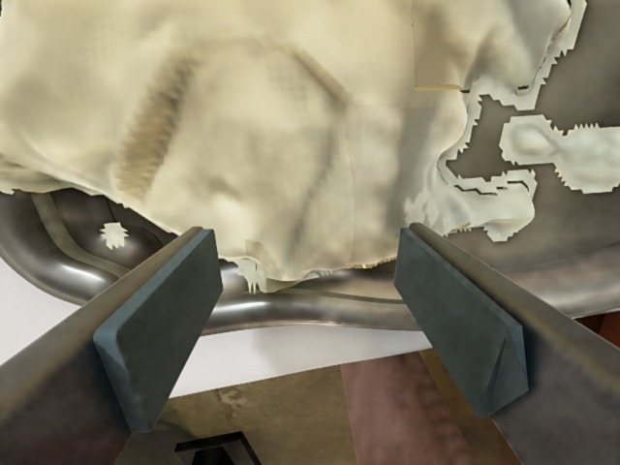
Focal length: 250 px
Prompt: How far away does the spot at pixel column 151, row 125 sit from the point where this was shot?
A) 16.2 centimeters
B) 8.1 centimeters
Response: B)

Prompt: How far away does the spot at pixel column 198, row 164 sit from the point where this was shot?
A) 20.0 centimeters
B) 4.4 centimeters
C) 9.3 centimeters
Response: C)

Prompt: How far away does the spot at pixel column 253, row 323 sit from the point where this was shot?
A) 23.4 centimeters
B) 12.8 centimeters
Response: B)

